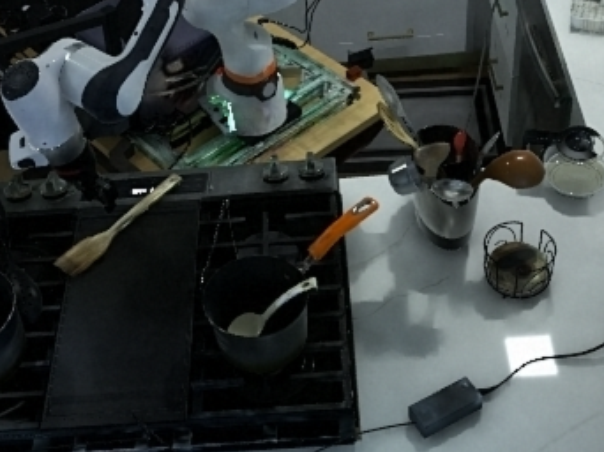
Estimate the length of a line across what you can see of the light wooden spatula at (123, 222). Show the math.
Real size ~ 29.3 cm
Opposite edges: (63, 270), (181, 178)
Size in pixels = sqrt((181 - 63)**2 + (270 - 178)**2) = 150 px
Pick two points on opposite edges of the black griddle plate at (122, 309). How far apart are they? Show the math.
Real size ~ 23.5 cm
Opposite edges: (62, 311), (192, 319)
Size in pixels = sqrt((192 - 62)**2 + (319 - 311)**2) = 130 px
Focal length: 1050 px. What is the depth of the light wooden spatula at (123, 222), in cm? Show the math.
Depth = focal length * real size / size in pixels = 1050 * 29.3 / 150 = 205.1 cm
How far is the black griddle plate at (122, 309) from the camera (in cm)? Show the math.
Depth = focal length * real size / size in pixels = 1050 * 23.5 / 130 = 189.8 cm
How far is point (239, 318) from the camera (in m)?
1.778
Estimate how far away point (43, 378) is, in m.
1.764
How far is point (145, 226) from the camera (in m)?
1.974
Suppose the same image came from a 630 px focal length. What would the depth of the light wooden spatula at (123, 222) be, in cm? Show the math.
Depth = focal length * real size / size in pixels = 630 * 29.3 / 150 = 123.1 cm
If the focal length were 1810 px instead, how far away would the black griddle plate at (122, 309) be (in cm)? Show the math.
Depth = focal length * real size / size in pixels = 1810 * 23.5 / 130 = 327.2 cm
